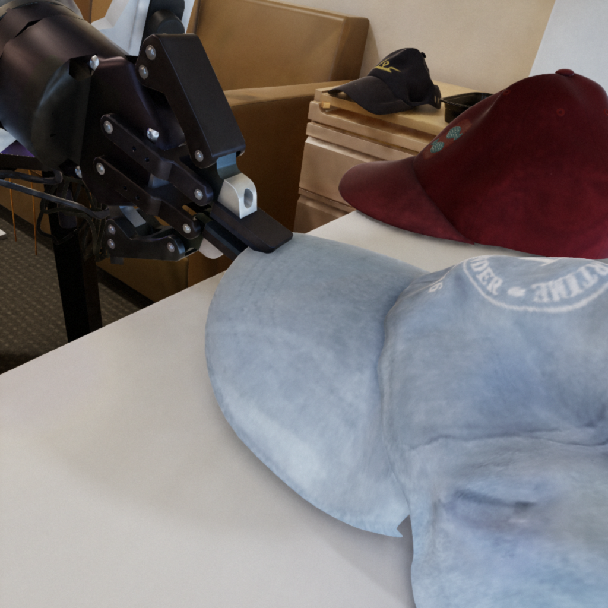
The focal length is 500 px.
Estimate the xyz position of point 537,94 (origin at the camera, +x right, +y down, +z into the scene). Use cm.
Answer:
(19.1, -17.1, 41.2)

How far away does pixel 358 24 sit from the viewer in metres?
1.479

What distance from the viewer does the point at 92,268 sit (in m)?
0.968

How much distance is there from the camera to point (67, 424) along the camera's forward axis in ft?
0.677

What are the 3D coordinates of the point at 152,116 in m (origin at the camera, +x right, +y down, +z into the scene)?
(-0.073, -0.091, 0.243)

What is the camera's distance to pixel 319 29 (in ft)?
4.841

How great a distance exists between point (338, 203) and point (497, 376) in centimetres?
103.1

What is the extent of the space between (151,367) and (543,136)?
351 millimetres

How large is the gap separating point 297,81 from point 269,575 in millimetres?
1571

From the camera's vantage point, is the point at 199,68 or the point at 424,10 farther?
the point at 424,10

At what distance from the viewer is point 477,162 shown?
421 millimetres

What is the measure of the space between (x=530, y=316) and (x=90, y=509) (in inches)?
6.45

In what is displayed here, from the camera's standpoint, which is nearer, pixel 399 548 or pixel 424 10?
pixel 399 548

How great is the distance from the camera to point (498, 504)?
0.432 ft

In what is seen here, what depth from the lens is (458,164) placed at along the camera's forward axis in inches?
16.81

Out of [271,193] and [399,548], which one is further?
[271,193]

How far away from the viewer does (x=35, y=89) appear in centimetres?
23.9
